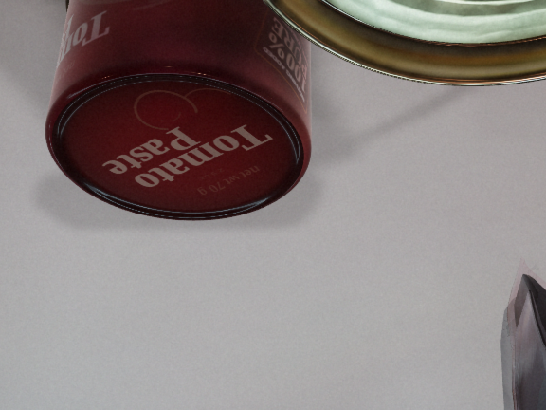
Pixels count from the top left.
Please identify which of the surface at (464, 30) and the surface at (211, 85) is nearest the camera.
The surface at (464, 30).
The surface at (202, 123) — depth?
157 mm.
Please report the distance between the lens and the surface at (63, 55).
159 mm.
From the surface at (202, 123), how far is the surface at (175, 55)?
17 mm.
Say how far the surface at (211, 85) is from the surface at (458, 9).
71 mm.
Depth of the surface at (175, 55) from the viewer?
144 mm.
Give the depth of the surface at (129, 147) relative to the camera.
164 mm.
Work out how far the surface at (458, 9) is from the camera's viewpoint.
83 mm.
